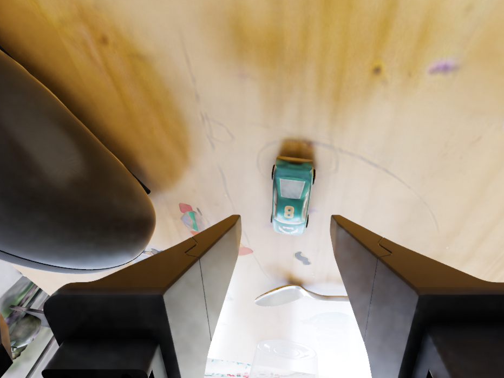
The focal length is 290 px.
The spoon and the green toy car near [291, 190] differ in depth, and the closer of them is the green toy car.
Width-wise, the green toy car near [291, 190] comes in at 0.02 m.
